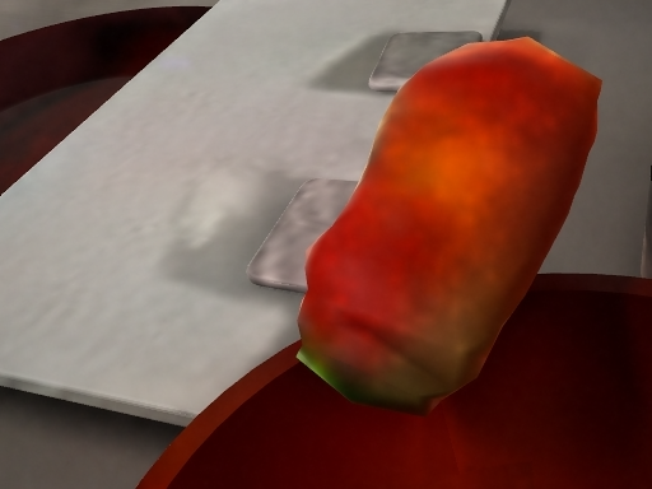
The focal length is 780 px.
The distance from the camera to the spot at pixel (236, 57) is 390 millimetres.
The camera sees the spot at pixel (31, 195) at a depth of 309 millimetres.
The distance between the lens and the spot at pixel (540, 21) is 441 millimetres.
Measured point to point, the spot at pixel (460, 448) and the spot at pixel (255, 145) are 168 millimetres apart.
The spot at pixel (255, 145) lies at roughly 313 millimetres from the camera.
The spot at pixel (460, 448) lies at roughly 182 millimetres from the camera.
